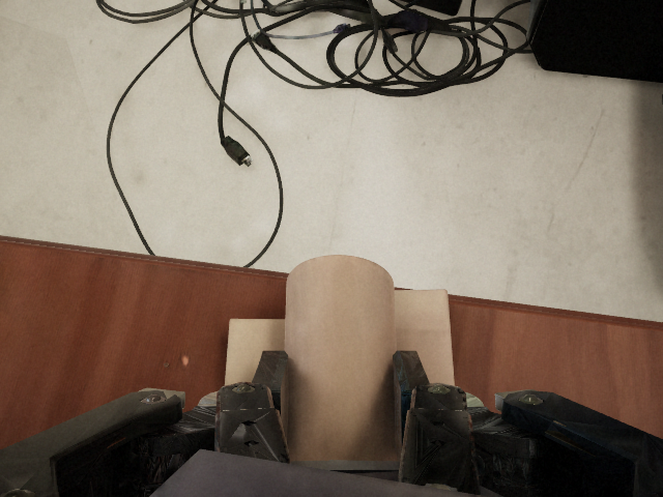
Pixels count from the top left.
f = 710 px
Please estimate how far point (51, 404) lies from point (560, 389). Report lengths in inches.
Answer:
6.3 in
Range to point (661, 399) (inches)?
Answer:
8.8 in
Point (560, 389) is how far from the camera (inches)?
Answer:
8.9 in
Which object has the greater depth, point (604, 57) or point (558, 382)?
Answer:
point (604, 57)
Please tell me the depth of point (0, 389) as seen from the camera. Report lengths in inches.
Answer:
8.9 in
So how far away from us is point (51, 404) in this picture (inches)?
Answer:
8.8 in
